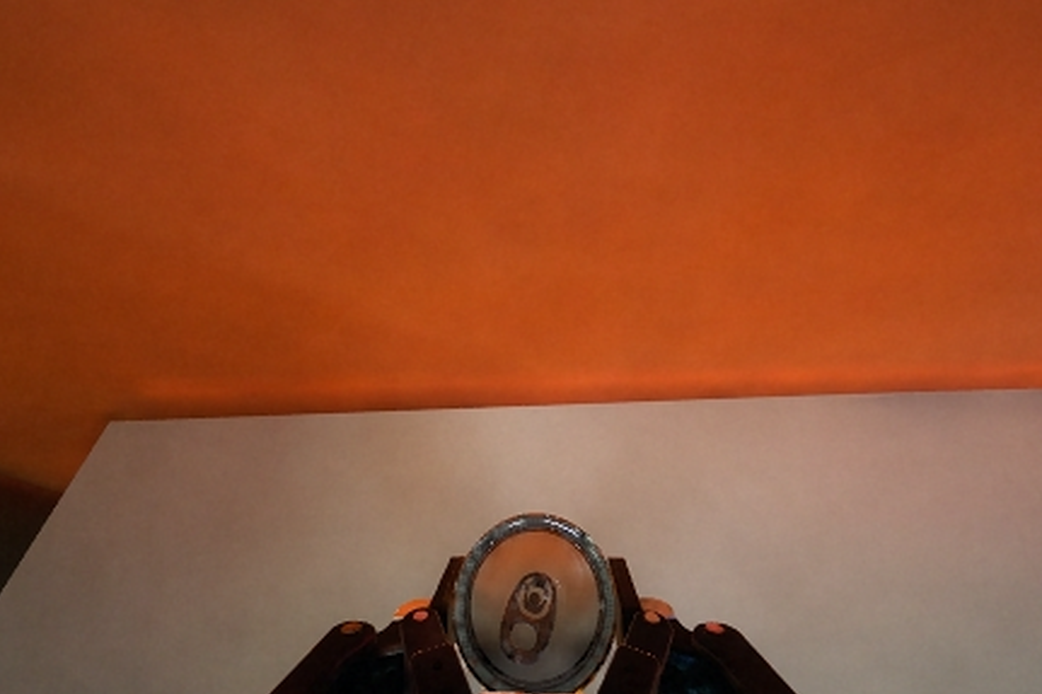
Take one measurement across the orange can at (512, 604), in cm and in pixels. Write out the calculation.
Actual size ≈ 5.4 cm
Opposite edges: (452, 604), (615, 604)
Size in the image = 615 − 452 = 163 px
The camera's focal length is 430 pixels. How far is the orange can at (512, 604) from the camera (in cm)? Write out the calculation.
Distance from the camera = focal length × actual size / size in the image = 430 × 5.4 / 163 = 14.2 cm
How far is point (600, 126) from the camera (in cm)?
14.6
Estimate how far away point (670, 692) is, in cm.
13.1
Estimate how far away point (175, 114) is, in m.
0.138
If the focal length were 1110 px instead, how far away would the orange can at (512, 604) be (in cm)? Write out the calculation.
Distance from the camera = focal length × actual size / size in the image = 1110 × 5.4 / 163 = 36.8 cm
